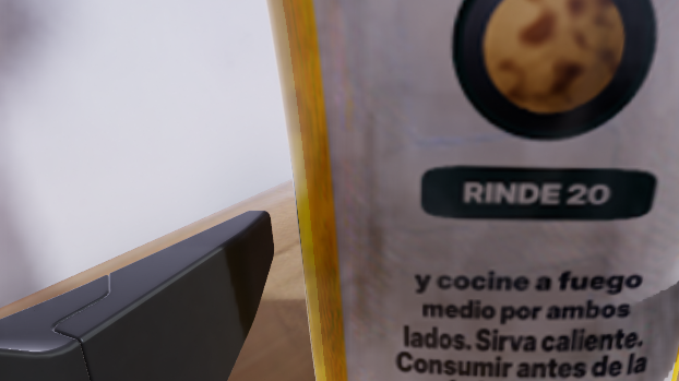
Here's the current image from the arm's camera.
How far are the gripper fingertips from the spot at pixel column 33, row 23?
202 mm
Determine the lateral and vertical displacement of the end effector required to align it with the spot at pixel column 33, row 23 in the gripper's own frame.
left by 169 mm, up by 27 mm
